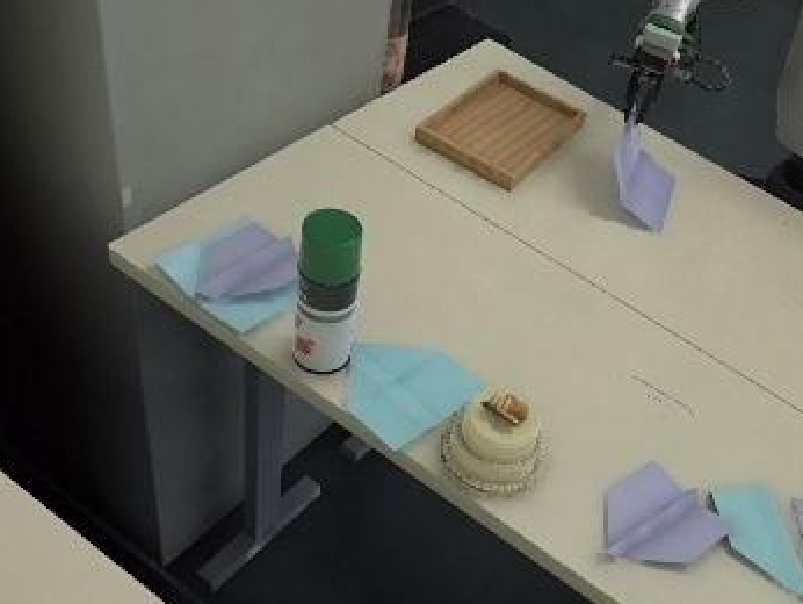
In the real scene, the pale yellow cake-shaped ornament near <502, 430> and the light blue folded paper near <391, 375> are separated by 0.17 meters, point to point.
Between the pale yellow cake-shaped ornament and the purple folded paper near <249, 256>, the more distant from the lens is the purple folded paper.
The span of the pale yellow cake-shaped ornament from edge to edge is 0.11 meters.
